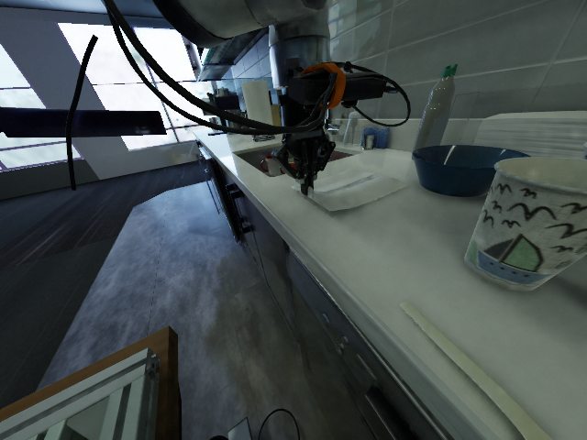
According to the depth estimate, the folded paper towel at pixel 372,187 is 16 inches from the camera.
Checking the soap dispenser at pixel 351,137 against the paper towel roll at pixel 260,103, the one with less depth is the soap dispenser.
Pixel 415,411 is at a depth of 6 inches.
